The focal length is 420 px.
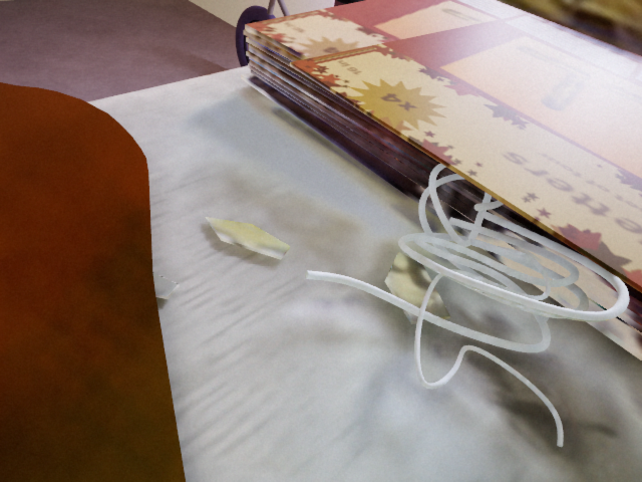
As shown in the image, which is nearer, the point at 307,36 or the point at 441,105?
the point at 441,105

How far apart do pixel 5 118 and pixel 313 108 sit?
10.2 cm

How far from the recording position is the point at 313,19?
0.18m

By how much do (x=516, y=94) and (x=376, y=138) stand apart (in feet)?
0.18

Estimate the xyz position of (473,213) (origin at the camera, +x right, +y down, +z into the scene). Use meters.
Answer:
(0.048, -0.009, 0.131)

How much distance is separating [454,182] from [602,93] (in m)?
0.09

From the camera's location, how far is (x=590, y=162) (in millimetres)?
128

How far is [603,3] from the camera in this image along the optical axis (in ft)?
0.73

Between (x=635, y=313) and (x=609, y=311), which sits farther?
(x=635, y=313)

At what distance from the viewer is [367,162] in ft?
0.49

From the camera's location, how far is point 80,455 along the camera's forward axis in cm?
7.2

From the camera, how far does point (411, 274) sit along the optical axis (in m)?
0.12

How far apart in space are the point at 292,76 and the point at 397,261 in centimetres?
8.7

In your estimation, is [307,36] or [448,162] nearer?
[448,162]

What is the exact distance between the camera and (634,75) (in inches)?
7.35

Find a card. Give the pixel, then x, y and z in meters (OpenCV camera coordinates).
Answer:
(526, 136), at (0.065, -0.033, 0.132)

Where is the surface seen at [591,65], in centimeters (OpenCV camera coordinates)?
(12.0, -7.8, 18.7)

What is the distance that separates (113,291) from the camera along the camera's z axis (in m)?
0.10
